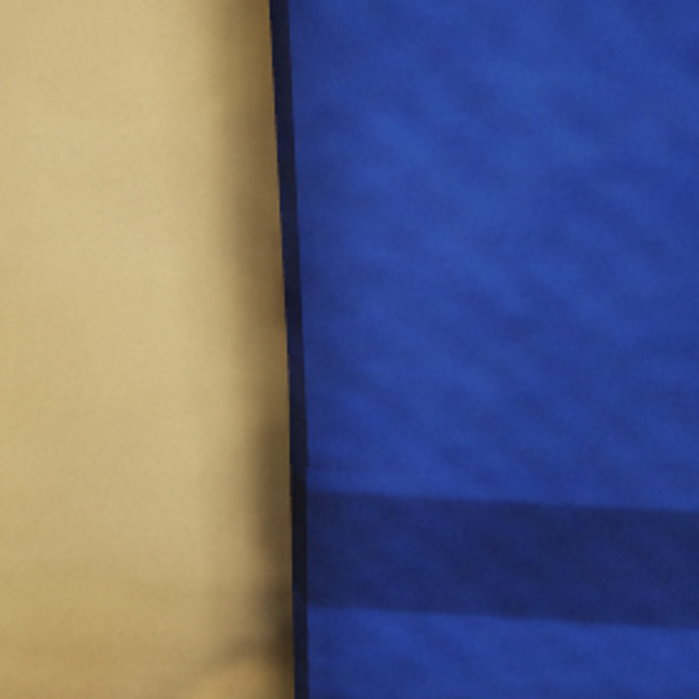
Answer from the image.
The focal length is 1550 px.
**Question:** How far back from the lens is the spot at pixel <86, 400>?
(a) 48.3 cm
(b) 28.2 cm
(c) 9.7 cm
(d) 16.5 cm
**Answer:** (c) 9.7 cm

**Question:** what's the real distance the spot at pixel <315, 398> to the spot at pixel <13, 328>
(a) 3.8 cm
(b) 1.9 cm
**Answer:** (b) 1.9 cm

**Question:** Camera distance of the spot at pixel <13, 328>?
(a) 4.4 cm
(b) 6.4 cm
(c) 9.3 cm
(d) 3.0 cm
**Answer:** (c) 9.3 cm

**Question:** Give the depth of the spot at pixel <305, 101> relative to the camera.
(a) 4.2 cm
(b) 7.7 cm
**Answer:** (b) 7.7 cm

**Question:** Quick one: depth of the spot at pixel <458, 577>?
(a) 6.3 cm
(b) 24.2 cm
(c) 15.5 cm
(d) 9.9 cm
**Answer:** (d) 9.9 cm

